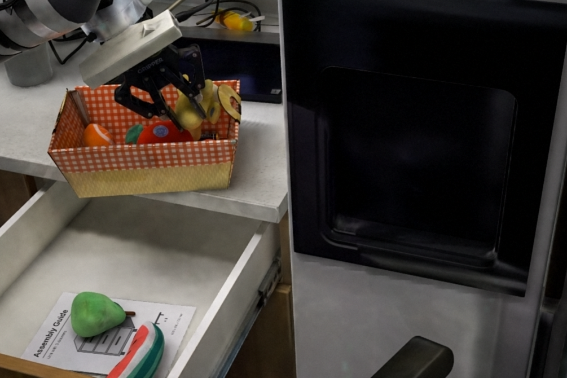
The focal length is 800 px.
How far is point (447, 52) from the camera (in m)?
0.78
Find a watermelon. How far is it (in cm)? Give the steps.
Position in the image: (145, 347)
Edge pixels: (128, 349), (157, 369)
Size in pixels = sqrt((157 - 128)^2 + (369 - 349)^2) = 35 px
Actual size: about 4.8 cm
Distance = focal length * actual size / size in pixels = 800 * 4.8 / 35 = 109.7 cm
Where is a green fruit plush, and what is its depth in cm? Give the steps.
Position in the image: (95, 308)
Edge pixels: (90, 291), (107, 329)
Size in pixels = sqrt((107 - 90)^2 + (329 - 291)^2) = 42 px
Actual size: about 6.0 cm
Distance = focal length * actual size / size in pixels = 800 * 6.0 / 42 = 114.3 cm
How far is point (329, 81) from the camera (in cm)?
85.8
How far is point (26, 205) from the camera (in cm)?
127.3
